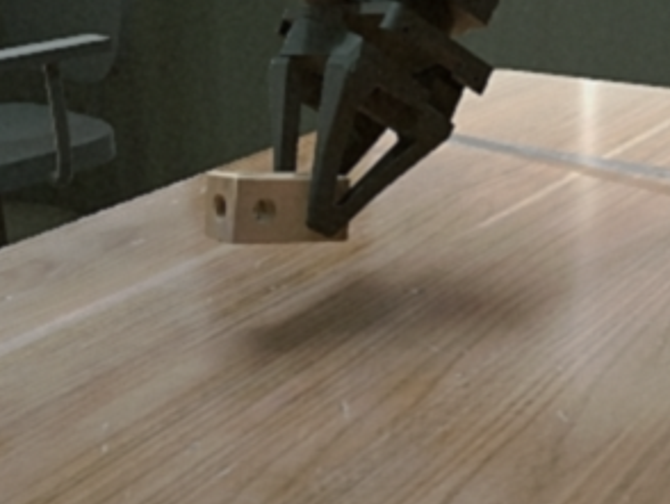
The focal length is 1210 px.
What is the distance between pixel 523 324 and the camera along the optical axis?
1.873 ft

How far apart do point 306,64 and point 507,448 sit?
21.8cm

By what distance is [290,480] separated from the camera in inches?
17.85

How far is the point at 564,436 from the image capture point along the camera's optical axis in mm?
473

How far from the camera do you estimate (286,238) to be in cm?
55.3

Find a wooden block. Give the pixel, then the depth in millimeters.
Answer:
[260, 217], 557 millimeters

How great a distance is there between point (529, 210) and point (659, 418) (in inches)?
10.11

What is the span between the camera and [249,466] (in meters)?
0.464

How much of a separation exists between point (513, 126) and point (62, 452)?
51.3 cm

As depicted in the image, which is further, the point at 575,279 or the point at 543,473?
the point at 575,279

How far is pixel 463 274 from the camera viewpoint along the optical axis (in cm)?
63.3

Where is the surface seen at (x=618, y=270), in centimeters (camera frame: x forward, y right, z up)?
(62.8, 14.8, -0.9)

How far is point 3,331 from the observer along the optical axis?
1.945 feet

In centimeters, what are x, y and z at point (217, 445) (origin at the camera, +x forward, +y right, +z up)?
(48.0, -4.6, -7.6)

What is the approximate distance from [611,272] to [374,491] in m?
0.237

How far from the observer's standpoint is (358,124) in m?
0.604
